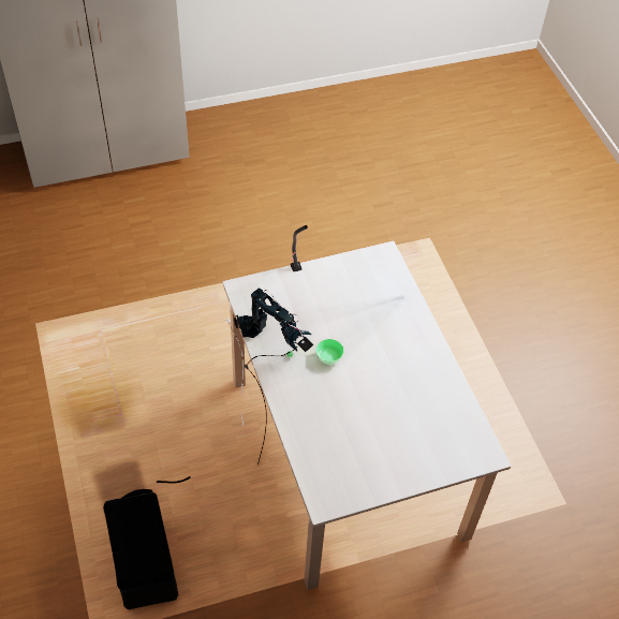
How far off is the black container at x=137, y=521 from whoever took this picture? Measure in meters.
4.06m.

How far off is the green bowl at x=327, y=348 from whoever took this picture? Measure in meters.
4.06m.

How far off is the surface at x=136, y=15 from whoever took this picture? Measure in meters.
4.85m.

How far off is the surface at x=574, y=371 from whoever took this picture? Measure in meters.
4.92m.

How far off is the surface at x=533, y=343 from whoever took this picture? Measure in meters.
5.02m.

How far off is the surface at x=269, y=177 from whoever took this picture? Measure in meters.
5.68m.

